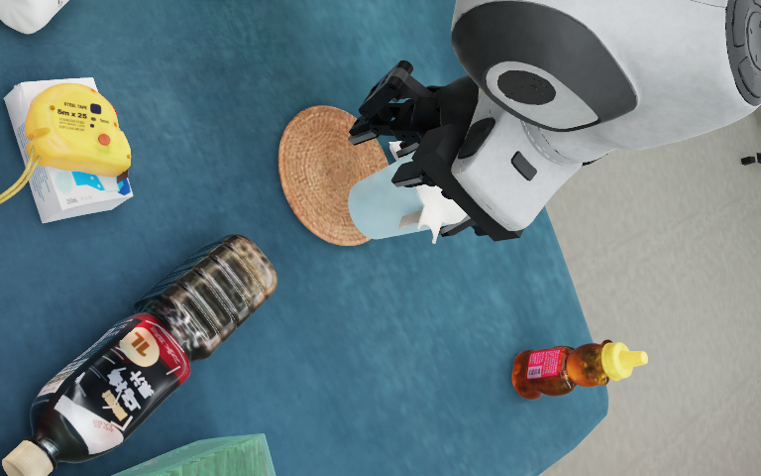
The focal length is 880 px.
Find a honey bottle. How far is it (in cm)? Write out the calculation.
Pixel: (529, 375)
Edge pixels: (560, 346), (566, 394)
Span in pixels = √((566 - 560)² + (394 - 346)²) = 48 px
True span ≈ 5.6 cm
Distance = focal length · true span / span in pixels = 880 · 5.6 / 48 = 102.7 cm
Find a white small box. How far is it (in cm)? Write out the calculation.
Pixel: (64, 188)
Edge pixels: (32, 195), (116, 179)
Span in pixels = √((116 - 32)² + (195 - 179)²) = 86 px
True span ≈ 6.7 cm
Distance = focal length · true span / span in pixels = 880 · 6.7 / 86 = 68.6 cm
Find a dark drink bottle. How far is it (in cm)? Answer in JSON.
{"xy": [75, 427], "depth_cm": 63.8}
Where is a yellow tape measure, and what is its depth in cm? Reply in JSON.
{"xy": [71, 140], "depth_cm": 67.2}
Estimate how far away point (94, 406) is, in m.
0.646
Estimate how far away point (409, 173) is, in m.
0.746
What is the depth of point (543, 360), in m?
1.047
